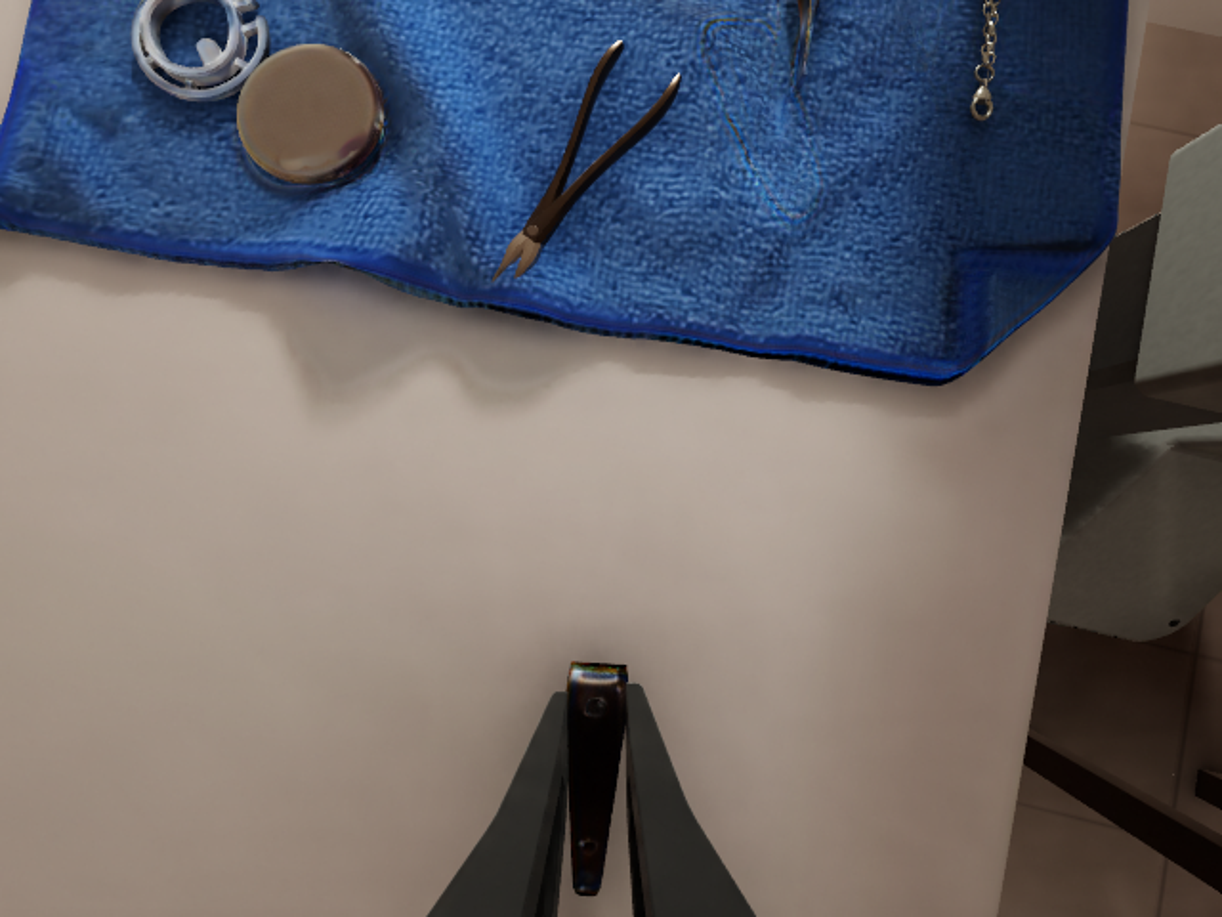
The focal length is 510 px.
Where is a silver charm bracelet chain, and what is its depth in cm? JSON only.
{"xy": [982, 98], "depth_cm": 14.3}
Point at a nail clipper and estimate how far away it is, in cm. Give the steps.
Pixel: (592, 814)
Endpoints: (586, 895), (597, 663)
Size in the image = √((597 - 586)² + (895 - 663)²) = 232 px
Real size ≈ 5.2 cm
Distance from the camera = focal length · real size / size in the image = 510 · 5.2 / 232 = 11.4 cm
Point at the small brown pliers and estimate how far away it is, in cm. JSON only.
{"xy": [545, 214], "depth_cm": 13.8}
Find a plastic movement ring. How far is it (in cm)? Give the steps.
Pixel: (231, 63)
Endpoints: (133, 50), (269, 50)
Size in the image = 269 - 133 = 136 px
Real size ≈ 3.9 cm
Distance from the camera = focal length · real size / size in the image = 510 · 3.9 / 136 = 14.6 cm
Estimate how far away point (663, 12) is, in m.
0.147
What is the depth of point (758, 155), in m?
0.144
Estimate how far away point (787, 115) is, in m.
0.146
